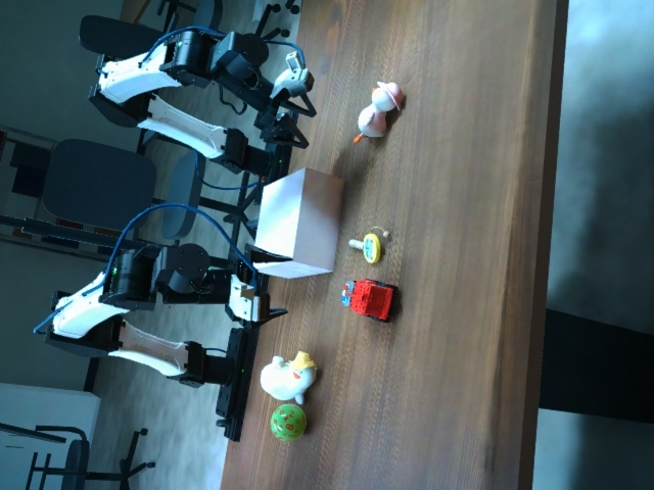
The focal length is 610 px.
Operator: Estimate how far from the lens the green ball at [293, 423] is. Measure in cm.
Robot: 110.7 cm
Operator: does the red toy fire truck at [363, 299] sit closer to the lens than the white duck toy at [273, 381] does
Robot: yes
Operator: What distance is there between the red toy fire truck at [363, 299] and the green ball at [293, 423] in cm?
Robot: 30.6 cm
Operator: How far into the scene is the spot at [556, 378], counting from the camera in cm?
Robot: 116.6 cm
Operator: In this photo, does the spot at [458, 142] lie less than 200 cm from the point the shot was taken from?
Robot: yes
Operator: the depth at the spot at [439, 169] in cm?
Robot: 97.1 cm
Operator: Which has the larger depth value, the spot at [334, 68] or the spot at [624, 34]?
Robot: the spot at [624, 34]
